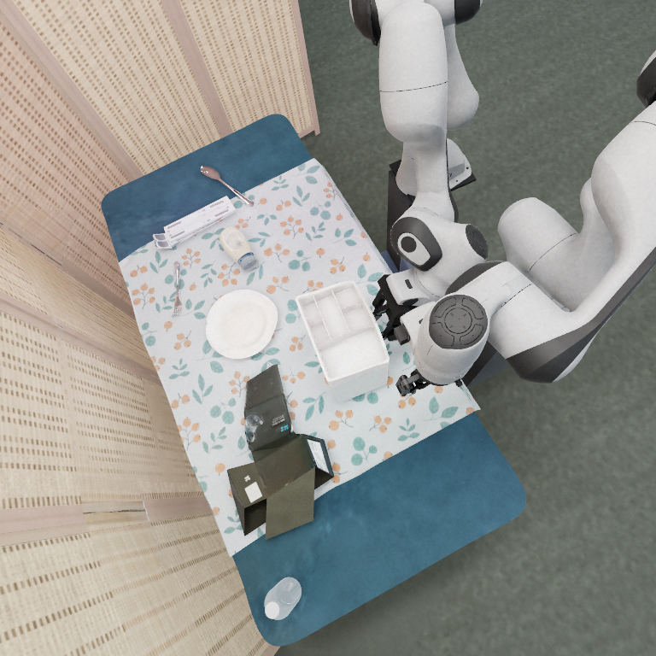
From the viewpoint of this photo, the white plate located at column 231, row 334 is 4.1 ft away.
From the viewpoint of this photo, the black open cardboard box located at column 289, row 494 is 3.3 ft away.
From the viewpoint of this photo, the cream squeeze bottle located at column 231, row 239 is 4.3 ft away.
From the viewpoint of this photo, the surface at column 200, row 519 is 4.9 ft away.
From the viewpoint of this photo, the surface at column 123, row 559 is 3.2 ft away.
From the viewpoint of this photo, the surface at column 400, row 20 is 2.2 ft away.
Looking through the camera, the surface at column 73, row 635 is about 2.4 ft away.
